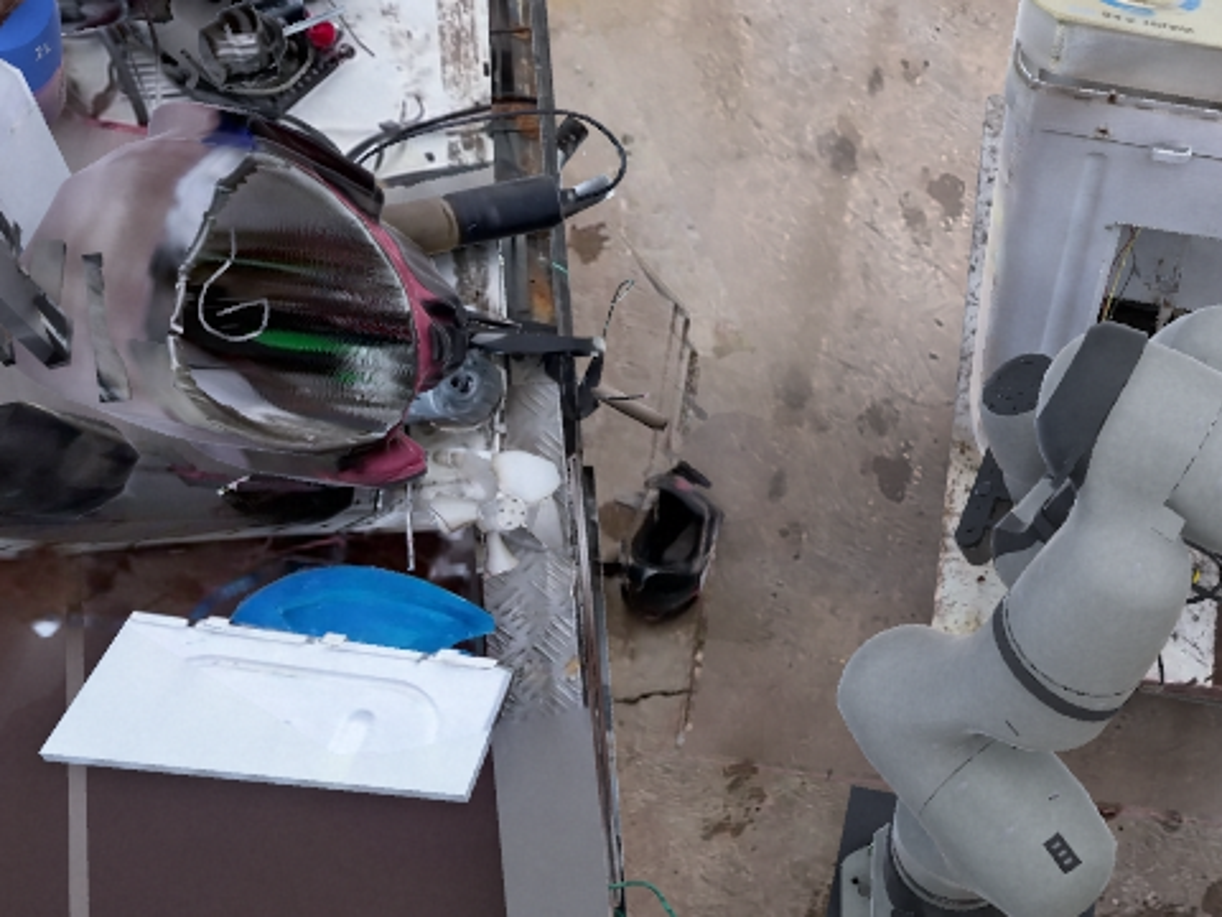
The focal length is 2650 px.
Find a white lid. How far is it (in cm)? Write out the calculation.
Position in the image: (403, 704)
Endpoints: (84, 683), (496, 724)
Apparent size = sqrt((496 - 84)^2 + (724 - 683)^2) = 414 px
Actual size: about 37.4 cm
Distance = focal length * actual size / apparent size = 2650 * 37.4 / 414 = 239.4 cm
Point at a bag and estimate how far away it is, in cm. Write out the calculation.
Position in the image: (299, 383)
Endpoints: (253, 471), (374, 174)
Apparent size = sqrt((374 - 253)^2 + (471 - 174)^2) = 321 px
Actual size: about 29.3 cm
Distance = focal length * actual size / apparent size = 2650 * 29.3 / 321 = 241.9 cm
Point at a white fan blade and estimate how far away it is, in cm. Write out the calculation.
Position in the image: (530, 497)
Endpoints: (443, 534), (554, 490)
Apparent size = sqrt((554 - 443)^2 + (534 - 490)^2) = 119 px
Actual size: about 11.2 cm
Distance = focal length * actual size / apparent size = 2650 * 11.2 / 119 = 249.4 cm
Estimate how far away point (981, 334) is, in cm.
234.5
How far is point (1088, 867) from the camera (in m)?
1.911
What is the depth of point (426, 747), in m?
2.380
